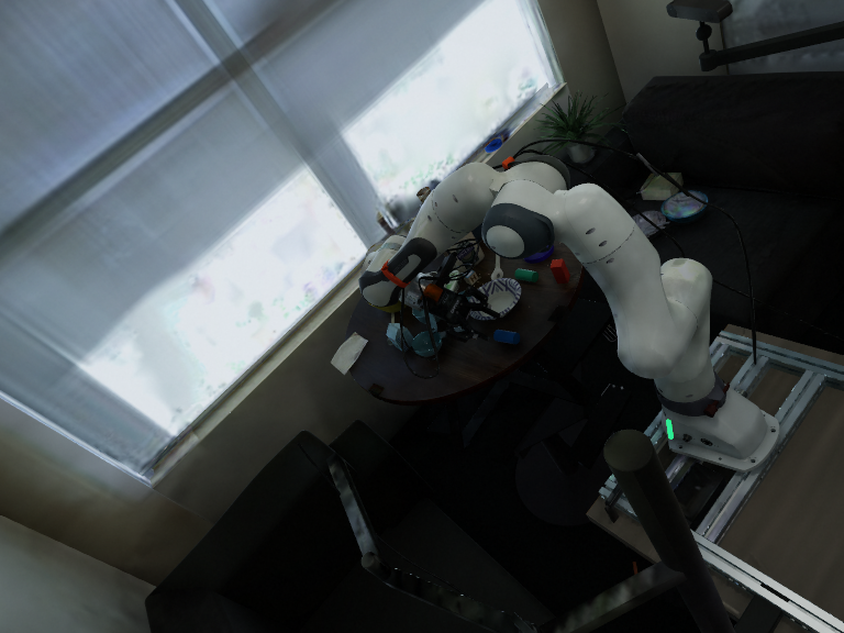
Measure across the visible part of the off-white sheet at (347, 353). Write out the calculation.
True size ≈ 12.2 cm
Edges: (337, 367), (361, 336)
Apparent size = √((361 - 337)² + (367 - 336)²) = 39 px
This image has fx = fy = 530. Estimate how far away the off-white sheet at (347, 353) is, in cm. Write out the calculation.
Distance from the camera = focal length · true size / apparent size = 530 · 12.2 / 39 = 165.8 cm
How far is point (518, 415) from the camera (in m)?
1.69
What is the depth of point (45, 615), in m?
1.57
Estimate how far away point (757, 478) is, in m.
1.04
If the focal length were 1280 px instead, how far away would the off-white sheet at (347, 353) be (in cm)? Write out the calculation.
Distance from the camera = focal length · true size / apparent size = 1280 · 12.2 / 39 = 400.4 cm
